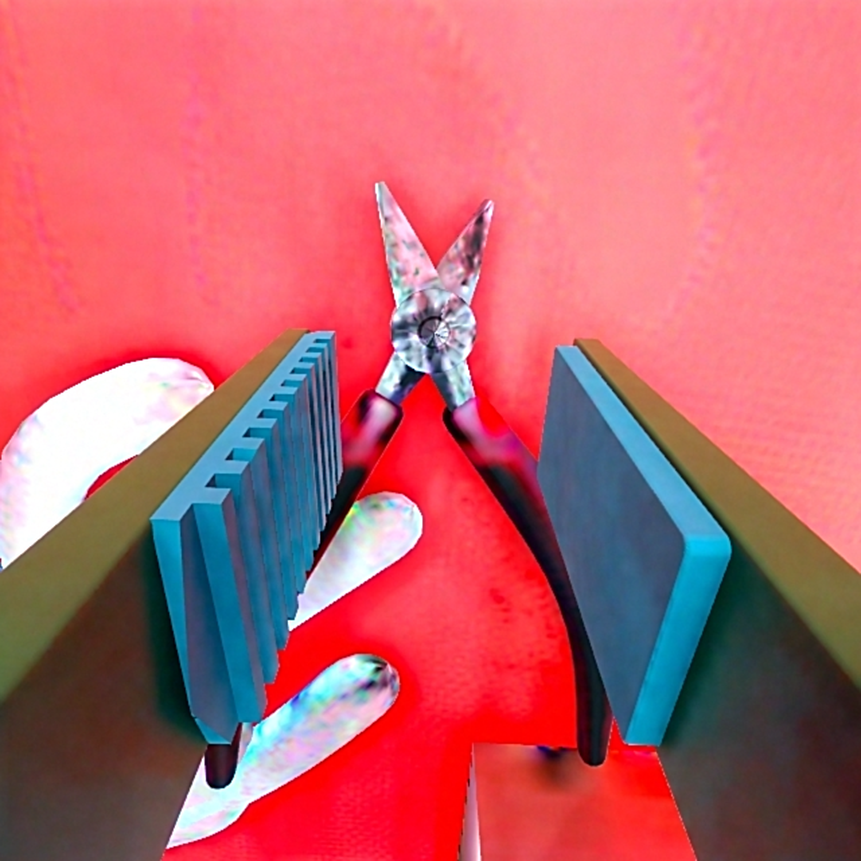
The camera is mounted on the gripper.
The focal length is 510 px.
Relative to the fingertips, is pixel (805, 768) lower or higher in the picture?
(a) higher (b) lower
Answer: (b)
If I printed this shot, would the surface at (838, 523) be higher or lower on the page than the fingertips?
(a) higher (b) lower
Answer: (b)
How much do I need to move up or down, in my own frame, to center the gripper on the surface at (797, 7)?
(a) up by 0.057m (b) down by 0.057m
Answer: (a)
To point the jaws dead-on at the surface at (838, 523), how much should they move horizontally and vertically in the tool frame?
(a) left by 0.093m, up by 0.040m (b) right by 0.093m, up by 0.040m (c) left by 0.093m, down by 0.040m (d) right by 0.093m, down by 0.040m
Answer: (d)
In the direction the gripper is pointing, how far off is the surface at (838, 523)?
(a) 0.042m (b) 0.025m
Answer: (b)
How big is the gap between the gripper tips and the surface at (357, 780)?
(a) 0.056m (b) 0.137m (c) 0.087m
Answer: (b)
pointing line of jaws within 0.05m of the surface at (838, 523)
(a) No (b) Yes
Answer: (a)
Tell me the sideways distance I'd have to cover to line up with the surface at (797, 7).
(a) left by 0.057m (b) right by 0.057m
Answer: (b)
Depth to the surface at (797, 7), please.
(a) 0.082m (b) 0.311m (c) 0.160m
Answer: (a)
